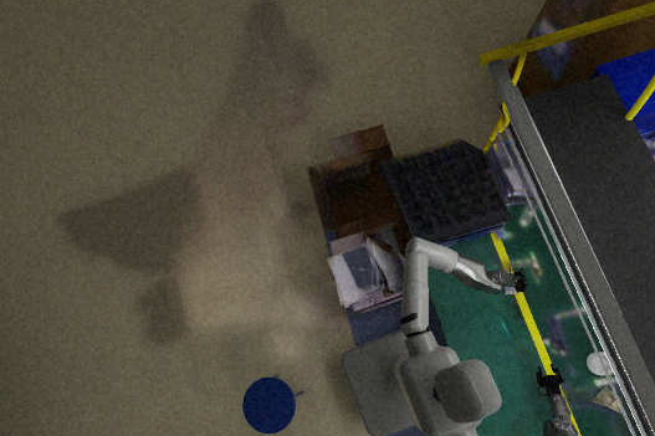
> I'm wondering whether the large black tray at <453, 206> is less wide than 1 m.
Yes.
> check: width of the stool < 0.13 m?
No.
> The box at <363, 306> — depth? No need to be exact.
Depth: 2.3 m.
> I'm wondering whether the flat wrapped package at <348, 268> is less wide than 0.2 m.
No.
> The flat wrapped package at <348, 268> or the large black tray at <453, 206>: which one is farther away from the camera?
The flat wrapped package is the farther one.
